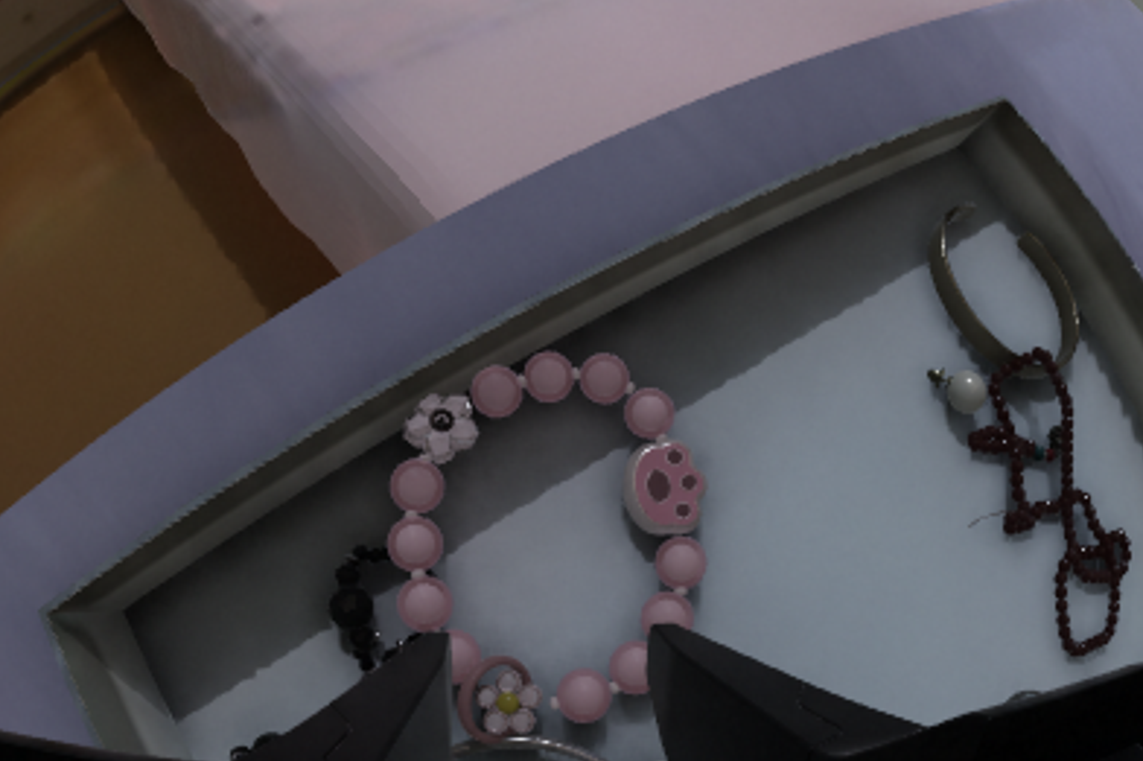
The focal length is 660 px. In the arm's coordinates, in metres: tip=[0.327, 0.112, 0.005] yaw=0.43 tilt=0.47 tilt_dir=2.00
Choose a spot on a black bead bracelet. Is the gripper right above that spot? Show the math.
Black bead bracelet: pixel (351, 613)
Spot straight below the gripper: (533, 650)
Offset right in the picture ≈ -0.041 m
Offset up in the picture ≈ 0.009 m
Picture right, in the arm's axes = (cos(yaw), sin(yaw)) = (cos(0.43), sin(0.43)) = (0.909, 0.417)
Picture up, in the arm's axes = (-sin(yaw), cos(yaw)) = (-0.417, 0.909)
Move = offset right · picture right + offset up · picture up = -0.041 · (0.909, 0.417) + 0.009 · (-0.417, 0.909) = (-0.041, -0.009) m
Goal = tip + move = (0.327, 0.112) + (-0.041, -0.009) = (0.286, 0.103) m
Length of the move = √((-0.041)² + (-0.009)²) = 0.042 m
Lined up (within 0.02 m)? 0.042 ≥ 0.02, so no
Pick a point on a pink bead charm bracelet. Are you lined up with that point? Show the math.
Pink bead charm bracelet: pixel (651, 500)
Spot straight below the gripper: (533, 650)
Offset right in the picture ≈ 0.028 m
Offset up in the picture ≈ 0.034 m
Picture right, in the arm's axes = (cos(yaw), sin(yaw)) = (cos(0.43), sin(0.43)) = (0.909, 0.417)
Picture up, in the arm's axes = (-sin(yaw), cos(yaw)) = (-0.417, 0.909)
Move = offset right · picture right + offset up · picture up = 0.028 · (0.909, 0.417) + 0.034 · (-0.417, 0.909) = (0.011, 0.043) m
Goal = tip + move = (0.327, 0.112) + (0.011, 0.043) = (0.338, 0.155) m
Length of the move = √(0.011² + 0.043²) = 0.044 m
Lined up (within 0.02 m)? 0.044 ≥ 0.02, so no
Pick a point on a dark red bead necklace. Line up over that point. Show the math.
Dark red bead necklace: pixel (1001, 441)
Spot straight below the gripper: (533, 650)
Offset right in the picture ≈ 0.149 m
Offset up in the picture ≈ 0.051 m
Picture right, in the arm's axes = (cos(yaw), sin(yaw)) = (cos(0.43), sin(0.43)) = (0.909, 0.417)
Picture up, in the arm's axes = (-sin(yaw), cos(yaw)) = (-0.417, 0.909)
Move = offset right · picture right + offset up · picture up = 0.149 · (0.909, 0.417) + 0.051 · (-0.417, 0.909) = (0.114, 0.108) m
Goal = tip + move = (0.327, 0.112) + (0.114, 0.108) = (0.441, 0.220) m
Length of the move = √(0.114² + 0.108²) = 0.157 m
Lined up to begin with (within 0.02 m)? 0.157 ≥ 0.02, so no
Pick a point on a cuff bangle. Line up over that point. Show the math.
Cuff bangle: pixel (952, 290)
Spot straight below the gripper: (533, 650)
Offset right in the picture ≈ 0.138 m
Offset up in the picture ≈ 0.100 m
Picture right, in the arm's axes = (cos(yaw), sin(yaw)) = (cos(0.43), sin(0.43)) = (0.909, 0.417)
Picture up, in the arm's axes = (-sin(yaw), cos(yaw)) = (-0.417, 0.909)
Move = offset right · picture right + offset up · picture up = 0.138 · (0.909, 0.417) + 0.100 · (-0.417, 0.909) = (0.084, 0.148) m
Goal = tip + move = (0.327, 0.112) + (0.084, 0.148) = (0.411, 0.260) m
Length of the move = √(0.084² + 0.148²) = 0.170 m
Lined up to begin with (within 0.02 m)? 0.170 ≥ 0.02, so no
